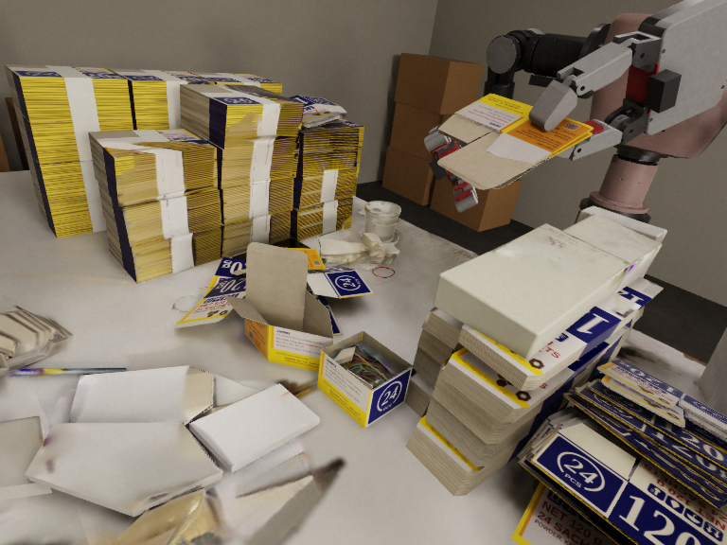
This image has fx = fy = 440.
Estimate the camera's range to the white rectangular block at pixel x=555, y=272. 49.6 cm, roughly.
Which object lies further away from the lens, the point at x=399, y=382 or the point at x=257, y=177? The farther one is the point at x=257, y=177.
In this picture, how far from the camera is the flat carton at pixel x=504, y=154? The camera is 53.5 cm from the flat carton at pixel x=504, y=154.
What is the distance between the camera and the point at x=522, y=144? I'd estimate 54.1 cm.
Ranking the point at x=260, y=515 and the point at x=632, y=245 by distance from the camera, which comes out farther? The point at x=632, y=245 is farther.
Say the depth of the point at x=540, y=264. Close to 50.7 cm.
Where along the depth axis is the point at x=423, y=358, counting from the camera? Looks like 61.3 cm.
